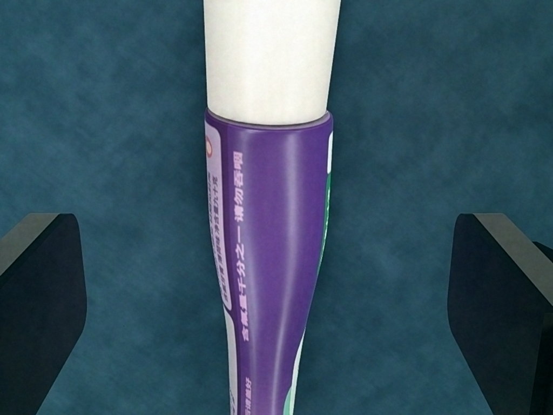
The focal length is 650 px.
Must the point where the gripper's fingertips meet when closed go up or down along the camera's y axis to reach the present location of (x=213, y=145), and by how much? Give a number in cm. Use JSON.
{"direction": "up", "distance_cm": 2.6}

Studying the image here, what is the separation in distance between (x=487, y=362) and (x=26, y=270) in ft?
0.218

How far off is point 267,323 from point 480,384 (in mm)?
85

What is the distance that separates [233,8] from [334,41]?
27 millimetres

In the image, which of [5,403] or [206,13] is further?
[206,13]

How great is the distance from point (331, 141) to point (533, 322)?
0.315ft

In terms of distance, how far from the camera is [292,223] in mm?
167

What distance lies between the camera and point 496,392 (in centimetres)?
9.1

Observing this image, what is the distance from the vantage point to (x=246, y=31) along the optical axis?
0.477ft

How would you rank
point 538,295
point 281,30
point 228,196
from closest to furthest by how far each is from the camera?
point 538,295, point 281,30, point 228,196

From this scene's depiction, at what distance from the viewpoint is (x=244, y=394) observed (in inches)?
7.35

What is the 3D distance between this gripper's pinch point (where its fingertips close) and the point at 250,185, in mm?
51

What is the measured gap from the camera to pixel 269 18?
143 millimetres

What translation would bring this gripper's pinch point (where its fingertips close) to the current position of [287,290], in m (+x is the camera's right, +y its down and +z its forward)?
(0.005, 0.012, 0.061)

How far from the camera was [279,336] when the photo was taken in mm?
177

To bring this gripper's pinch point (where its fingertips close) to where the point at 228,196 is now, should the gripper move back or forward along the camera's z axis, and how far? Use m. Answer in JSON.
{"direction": "forward", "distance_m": 0.053}

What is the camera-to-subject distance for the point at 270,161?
0.157m

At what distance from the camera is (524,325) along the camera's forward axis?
3.17 inches

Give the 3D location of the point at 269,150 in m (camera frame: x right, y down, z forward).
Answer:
(-0.002, -0.014, 0.156)

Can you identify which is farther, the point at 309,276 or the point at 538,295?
the point at 309,276

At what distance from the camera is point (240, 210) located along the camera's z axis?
165mm

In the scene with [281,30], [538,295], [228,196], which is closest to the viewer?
[538,295]

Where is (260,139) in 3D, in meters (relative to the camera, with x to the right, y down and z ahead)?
(-0.004, -0.016, 0.154)

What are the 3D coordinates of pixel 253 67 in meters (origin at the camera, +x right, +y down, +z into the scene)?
(-0.005, -0.032, 0.149)

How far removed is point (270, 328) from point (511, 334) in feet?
0.320

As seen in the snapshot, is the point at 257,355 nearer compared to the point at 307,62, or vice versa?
the point at 307,62

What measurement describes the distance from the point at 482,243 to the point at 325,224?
0.081 meters
